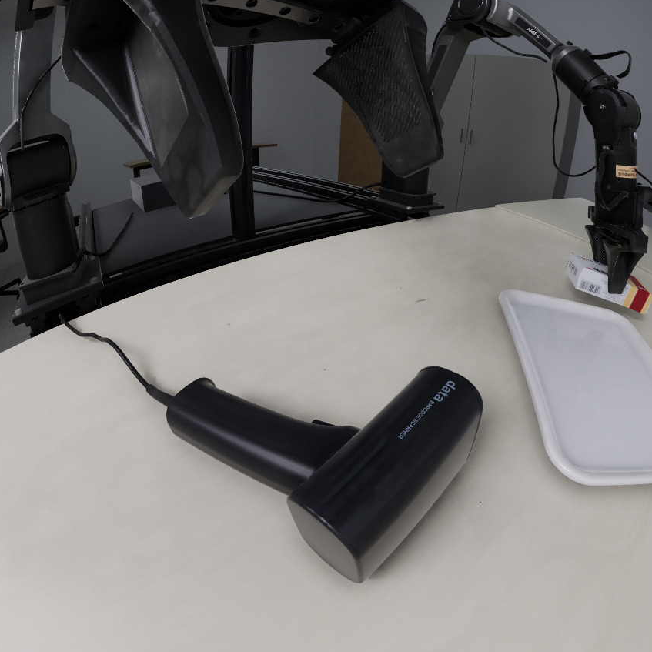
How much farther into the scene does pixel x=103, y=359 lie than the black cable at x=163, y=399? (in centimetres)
5.7cm.

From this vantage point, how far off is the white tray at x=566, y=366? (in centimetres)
24.7cm.

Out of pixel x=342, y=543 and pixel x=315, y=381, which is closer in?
Pixel x=342, y=543.

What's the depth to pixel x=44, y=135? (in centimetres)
23.1cm.

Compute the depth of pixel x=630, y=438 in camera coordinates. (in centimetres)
17.1cm.

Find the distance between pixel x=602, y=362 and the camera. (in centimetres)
24.9cm.

